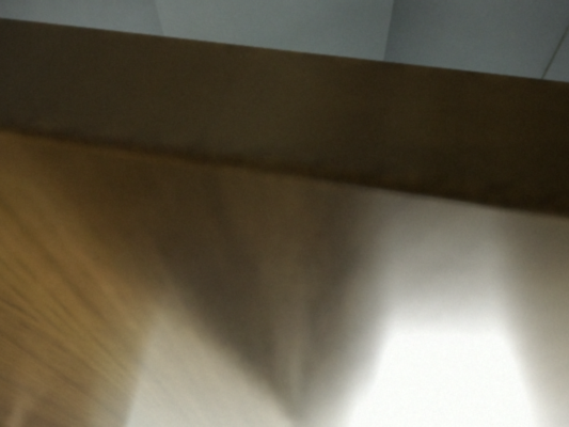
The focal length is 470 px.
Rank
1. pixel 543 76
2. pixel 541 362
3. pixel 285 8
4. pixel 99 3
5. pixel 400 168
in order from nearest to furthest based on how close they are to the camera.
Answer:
pixel 400 168, pixel 541 362, pixel 99 3, pixel 285 8, pixel 543 76

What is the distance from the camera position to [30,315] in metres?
0.11

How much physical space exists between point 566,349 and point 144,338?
0.263 ft

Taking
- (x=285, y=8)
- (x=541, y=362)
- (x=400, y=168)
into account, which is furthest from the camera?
(x=285, y=8)

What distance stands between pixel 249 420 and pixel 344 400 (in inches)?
2.18

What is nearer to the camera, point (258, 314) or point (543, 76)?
point (258, 314)

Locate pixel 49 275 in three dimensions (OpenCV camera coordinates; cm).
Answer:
(-4.2, 1.1, 8.4)

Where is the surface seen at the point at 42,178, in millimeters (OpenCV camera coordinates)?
(-30, -4, 57)

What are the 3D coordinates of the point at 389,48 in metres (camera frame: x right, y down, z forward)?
(0.411, -0.648, 1.836)

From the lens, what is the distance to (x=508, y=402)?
86mm

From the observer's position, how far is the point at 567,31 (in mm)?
1580

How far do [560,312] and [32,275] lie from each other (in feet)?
0.28

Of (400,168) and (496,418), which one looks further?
(496,418)

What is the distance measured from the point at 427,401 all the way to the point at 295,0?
5.076ft

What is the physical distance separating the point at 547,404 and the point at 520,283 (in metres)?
0.04

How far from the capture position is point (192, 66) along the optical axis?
5.5 cm

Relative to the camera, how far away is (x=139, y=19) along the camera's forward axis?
1.20 m

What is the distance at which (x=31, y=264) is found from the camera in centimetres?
8.1

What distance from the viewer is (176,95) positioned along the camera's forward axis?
0.05 metres

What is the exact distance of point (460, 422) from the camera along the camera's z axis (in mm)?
103

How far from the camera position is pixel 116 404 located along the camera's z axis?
183mm

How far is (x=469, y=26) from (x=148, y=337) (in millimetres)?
1856

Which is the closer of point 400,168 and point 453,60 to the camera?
point 400,168
